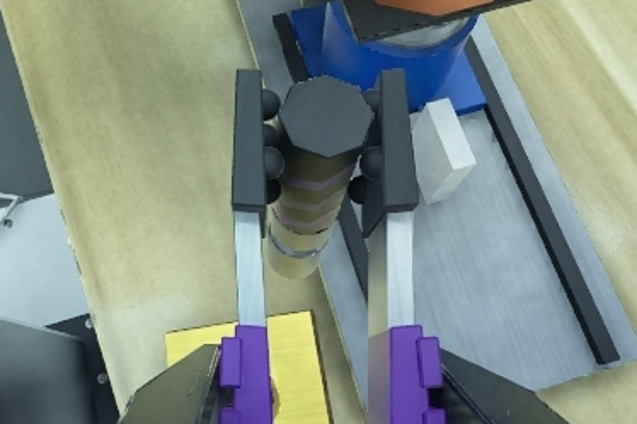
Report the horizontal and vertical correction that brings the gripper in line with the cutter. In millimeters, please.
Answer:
2 mm left, 5 mm up
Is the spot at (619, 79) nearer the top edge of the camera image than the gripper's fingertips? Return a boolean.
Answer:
true
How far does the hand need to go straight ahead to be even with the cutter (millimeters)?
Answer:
~24 mm
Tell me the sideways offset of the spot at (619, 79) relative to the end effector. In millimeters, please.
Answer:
141 mm right
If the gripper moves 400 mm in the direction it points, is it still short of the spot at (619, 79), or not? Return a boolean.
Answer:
false
